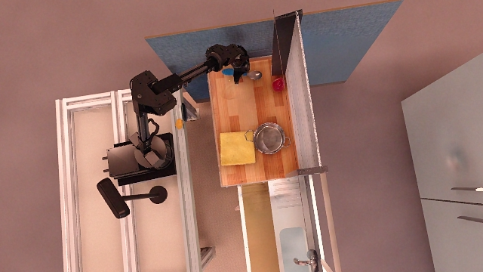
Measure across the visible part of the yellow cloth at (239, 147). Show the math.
Real size ≈ 10.7 cm
Opposite edges: (220, 149), (254, 147)
Size in pixels = √((254 − 220)² + (149 − 147)²) = 34 px
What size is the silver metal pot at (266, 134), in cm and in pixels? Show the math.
Real size ≈ 10.1 cm
Opposite edges: (254, 144), (283, 131)
Size in pixels = √((283 − 254)² + (144 − 131)²) = 32 px
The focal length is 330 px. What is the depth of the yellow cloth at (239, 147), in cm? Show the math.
Distance = focal length × real size ÷ size in pixels = 330 × 10.7 ÷ 34 = 103.9 cm
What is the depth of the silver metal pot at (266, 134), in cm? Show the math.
Distance = focal length × real size ÷ size in pixels = 330 × 10.1 ÷ 32 = 104.2 cm
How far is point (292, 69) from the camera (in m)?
0.868
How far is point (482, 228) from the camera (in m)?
1.036
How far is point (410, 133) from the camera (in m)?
1.440
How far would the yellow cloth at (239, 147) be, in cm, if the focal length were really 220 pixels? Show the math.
Distance = focal length × real size ÷ size in pixels = 220 × 10.7 ÷ 34 = 69.2 cm
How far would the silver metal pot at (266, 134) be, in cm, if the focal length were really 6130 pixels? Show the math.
Distance = focal length × real size ÷ size in pixels = 6130 × 10.1 ÷ 32 = 1934.8 cm
